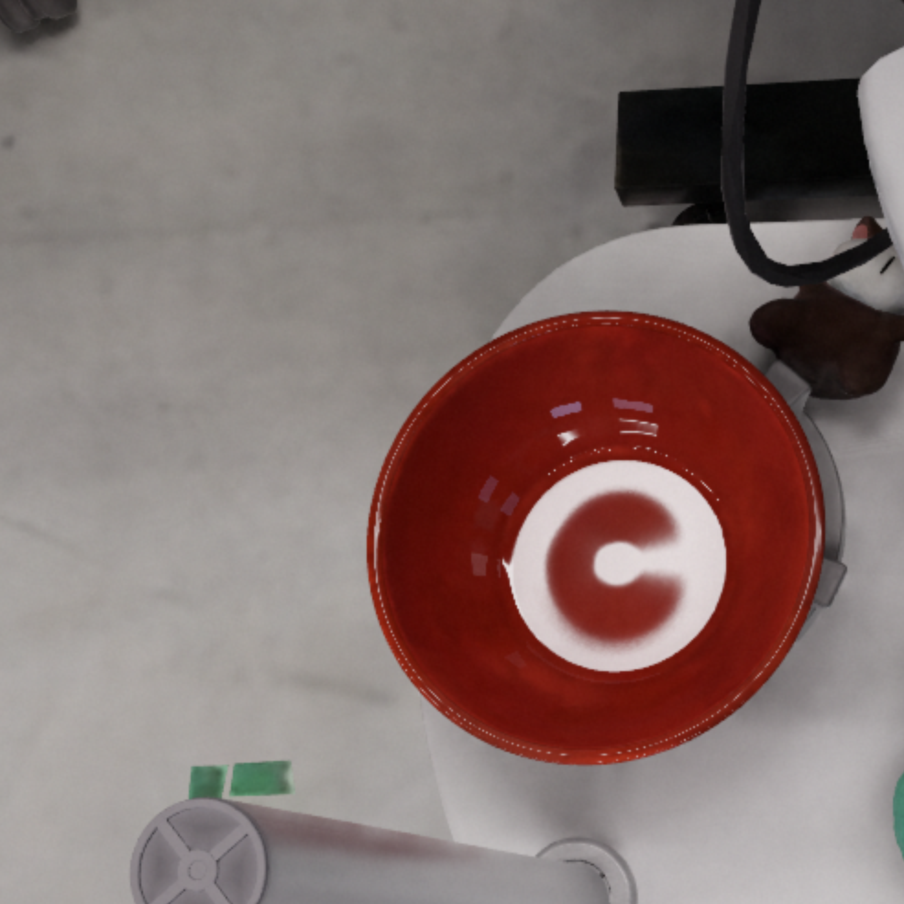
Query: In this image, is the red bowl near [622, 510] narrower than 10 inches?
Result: Yes.
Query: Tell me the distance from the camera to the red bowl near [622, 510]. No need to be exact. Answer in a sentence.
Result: From the viewpoint of this photo, the red bowl near [622, 510] is 25 inches away.
